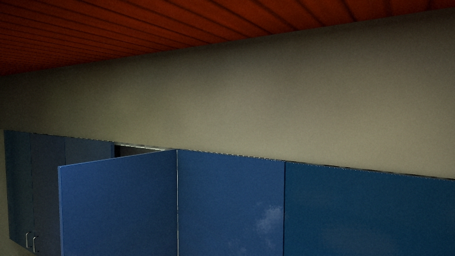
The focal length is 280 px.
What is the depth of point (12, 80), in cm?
196.5
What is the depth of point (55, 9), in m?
0.666
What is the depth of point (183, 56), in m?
1.090
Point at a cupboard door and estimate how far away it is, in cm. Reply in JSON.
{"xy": [18, 161], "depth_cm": 194.6}
